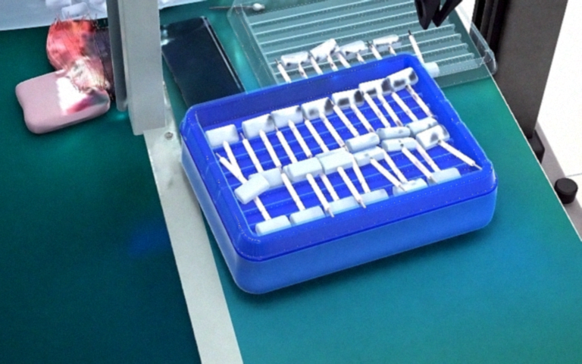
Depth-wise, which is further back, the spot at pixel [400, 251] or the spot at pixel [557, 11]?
the spot at pixel [557, 11]
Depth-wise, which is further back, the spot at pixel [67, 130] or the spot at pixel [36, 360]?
the spot at pixel [67, 130]
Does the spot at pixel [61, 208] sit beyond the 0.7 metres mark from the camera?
yep
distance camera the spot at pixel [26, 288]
about 1.28 metres
